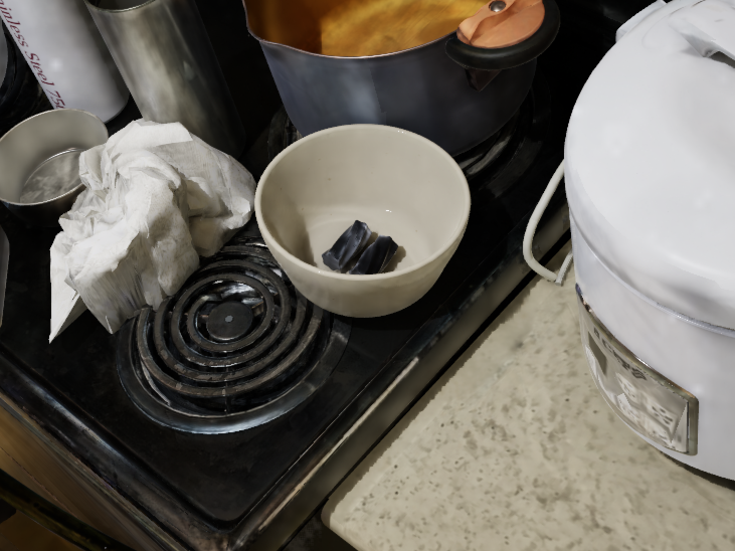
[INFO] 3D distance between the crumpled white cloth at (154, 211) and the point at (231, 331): 10.8 cm
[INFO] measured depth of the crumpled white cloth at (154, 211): 89.0 cm
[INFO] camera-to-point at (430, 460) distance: 87.8 cm
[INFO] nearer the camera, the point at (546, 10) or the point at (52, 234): The point at (546, 10)
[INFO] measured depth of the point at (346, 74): 88.8 cm
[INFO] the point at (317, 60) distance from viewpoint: 88.6 cm
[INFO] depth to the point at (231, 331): 91.9 cm
